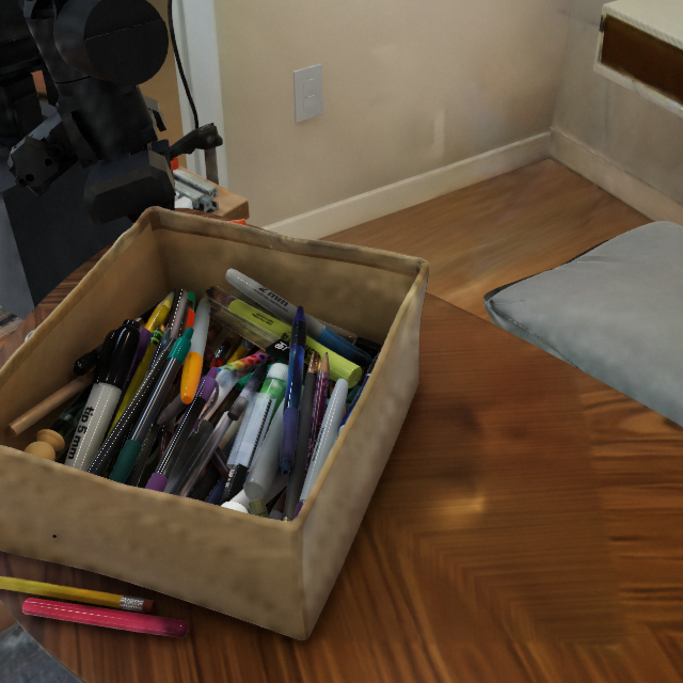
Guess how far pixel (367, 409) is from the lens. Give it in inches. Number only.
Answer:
20.5
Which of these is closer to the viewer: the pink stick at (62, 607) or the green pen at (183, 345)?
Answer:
pink stick
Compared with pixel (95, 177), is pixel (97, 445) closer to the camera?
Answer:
Yep.
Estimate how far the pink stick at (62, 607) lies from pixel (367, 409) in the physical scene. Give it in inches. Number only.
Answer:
8.0
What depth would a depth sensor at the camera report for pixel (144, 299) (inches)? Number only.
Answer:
26.2
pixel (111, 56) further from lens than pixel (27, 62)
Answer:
Nope.
